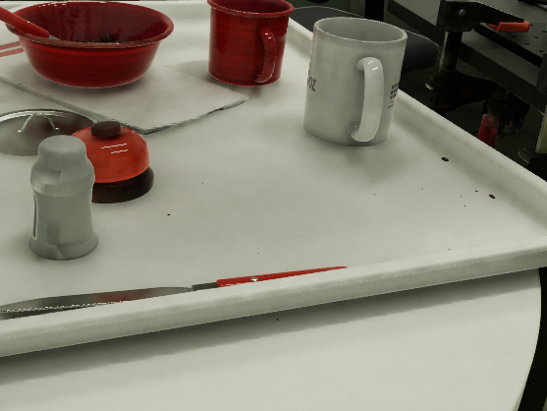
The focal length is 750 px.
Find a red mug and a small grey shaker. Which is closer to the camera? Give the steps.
Red mug: pixel (258, 26), depth ~ 75.5 cm
Small grey shaker: pixel (69, 214), depth ~ 45.5 cm
Compare the depths: 45.5 < 75.5
Closer: small grey shaker
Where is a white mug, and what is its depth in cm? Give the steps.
Position in the image: (354, 48)
Edge pixels: (307, 76), (397, 87)
Span in pixels = sqrt((397 - 307)**2 + (87 - 76)**2) = 91 px
Physical span ~ 7.9 cm
Depth = focal length * physical span / span in pixels = 750 * 7.9 / 91 = 65.1 cm
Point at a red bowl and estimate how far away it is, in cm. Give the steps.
Position in the image: (55, 68)
Edge pixels: (20, 44), (161, 44)
Span in pixels = 161 - 20 = 141 px
Physical span ~ 13.3 cm
Depth = focal length * physical span / span in pixels = 750 * 13.3 / 141 = 70.7 cm
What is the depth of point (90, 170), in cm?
45.8
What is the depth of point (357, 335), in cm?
42.6
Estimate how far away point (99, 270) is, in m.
0.456
